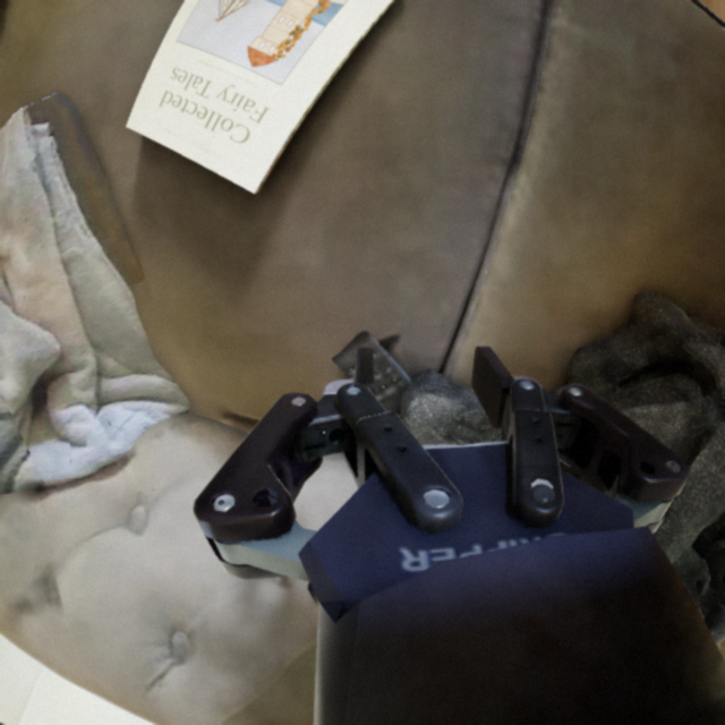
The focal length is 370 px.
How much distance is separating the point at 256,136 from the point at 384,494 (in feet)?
0.743

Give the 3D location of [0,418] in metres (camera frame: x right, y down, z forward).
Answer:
(-0.380, 0.059, 0.251)

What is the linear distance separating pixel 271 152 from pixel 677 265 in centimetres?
33.7

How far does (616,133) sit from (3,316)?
21.97 inches

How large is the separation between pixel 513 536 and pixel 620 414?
6.8 cm

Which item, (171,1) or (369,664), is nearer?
(369,664)

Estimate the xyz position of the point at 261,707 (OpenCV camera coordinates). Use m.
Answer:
(-0.088, 0.298, 0.211)

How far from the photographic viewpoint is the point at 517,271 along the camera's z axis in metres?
0.270

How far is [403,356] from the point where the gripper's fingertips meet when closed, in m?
0.151

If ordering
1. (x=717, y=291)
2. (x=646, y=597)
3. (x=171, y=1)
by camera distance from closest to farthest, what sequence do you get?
(x=646, y=597)
(x=171, y=1)
(x=717, y=291)

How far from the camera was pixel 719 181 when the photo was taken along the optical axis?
0.595 ft

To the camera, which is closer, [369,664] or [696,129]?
[369,664]

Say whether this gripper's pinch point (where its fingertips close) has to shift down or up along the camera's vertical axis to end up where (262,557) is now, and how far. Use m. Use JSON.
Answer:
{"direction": "down", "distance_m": 0.047}

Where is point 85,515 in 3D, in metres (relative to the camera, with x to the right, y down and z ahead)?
(-0.285, 0.158, 0.281)

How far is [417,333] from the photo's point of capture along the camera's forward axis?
0.312 m

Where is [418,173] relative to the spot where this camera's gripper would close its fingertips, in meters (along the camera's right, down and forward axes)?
(0.011, -0.135, 0.065)

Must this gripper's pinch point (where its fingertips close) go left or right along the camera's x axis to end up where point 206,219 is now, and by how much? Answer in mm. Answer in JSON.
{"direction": "left", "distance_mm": 153}

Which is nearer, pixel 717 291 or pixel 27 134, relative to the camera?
pixel 27 134

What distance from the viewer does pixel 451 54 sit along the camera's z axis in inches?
7.44

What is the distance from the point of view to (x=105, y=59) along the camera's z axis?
181mm

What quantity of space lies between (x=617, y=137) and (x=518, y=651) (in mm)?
315

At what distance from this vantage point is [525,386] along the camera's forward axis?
124mm

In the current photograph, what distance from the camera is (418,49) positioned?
0.187 m

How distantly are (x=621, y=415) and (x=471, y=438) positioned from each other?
0.190 metres

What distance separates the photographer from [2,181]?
0.184 metres

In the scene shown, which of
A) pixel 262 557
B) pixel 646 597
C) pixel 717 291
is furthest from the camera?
pixel 717 291

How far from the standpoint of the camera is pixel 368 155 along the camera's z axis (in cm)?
23.1
